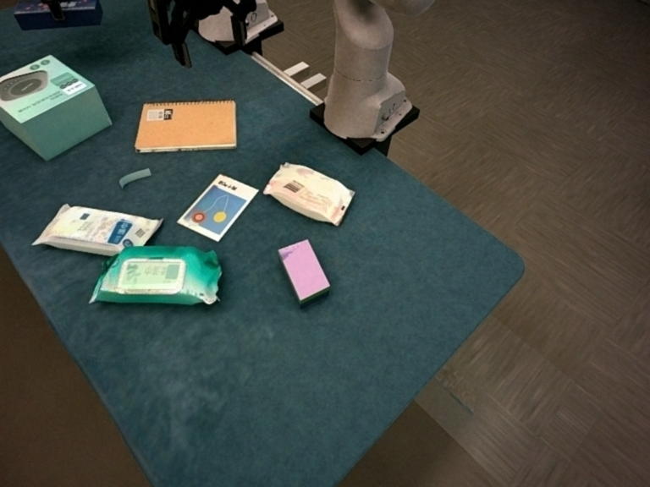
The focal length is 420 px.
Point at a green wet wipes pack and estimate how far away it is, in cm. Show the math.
Position in the image: (123, 276)
Edges: (101, 274), (220, 276)
Size in pixels = sqrt((220 - 101)^2 + (276 - 274)^2) = 119 px
Real size ≈ 20.1 cm
Depth = focal length * real size / size in pixels = 420 * 20.1 / 119 = 70.9 cm
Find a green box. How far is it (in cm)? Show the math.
Position in the image: (60, 117)
Edges: (7, 128), (89, 82)
Size in pixels = sqrt((89 - 7)^2 + (128 - 82)^2) = 94 px
Real size ≈ 20.7 cm
Depth = focal length * real size / size in pixels = 420 * 20.7 / 94 = 92.5 cm
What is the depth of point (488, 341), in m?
1.500
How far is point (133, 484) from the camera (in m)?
1.201
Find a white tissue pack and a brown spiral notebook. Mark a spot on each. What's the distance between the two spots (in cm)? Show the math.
White tissue pack: at (330, 195), depth ≈ 82.7 cm
Brown spiral notebook: at (209, 123), depth ≈ 96.5 cm
Gap in the image plane ≈ 33.0 cm
Depth gap = 96.5 - 82.7 = 13.8 cm
Total distance = sqrt(gap in the image plane^2 + depth gap^2) = sqrt(33.0^2 + 13.8^2) = 35.8 cm
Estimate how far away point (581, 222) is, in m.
1.834
